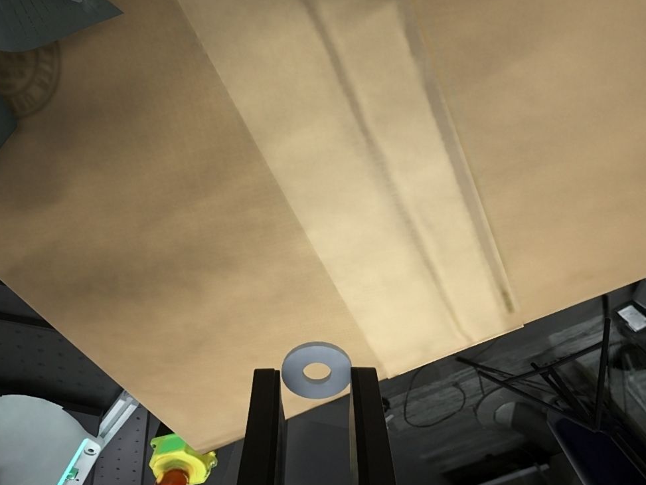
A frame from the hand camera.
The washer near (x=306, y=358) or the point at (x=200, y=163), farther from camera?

the point at (x=200, y=163)

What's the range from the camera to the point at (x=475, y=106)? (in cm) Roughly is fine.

about 13 cm

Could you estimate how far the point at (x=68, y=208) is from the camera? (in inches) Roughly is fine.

about 5 in

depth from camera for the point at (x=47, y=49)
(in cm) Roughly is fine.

about 11 cm

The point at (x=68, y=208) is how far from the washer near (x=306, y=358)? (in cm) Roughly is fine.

about 13 cm

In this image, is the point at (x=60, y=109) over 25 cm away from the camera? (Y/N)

N

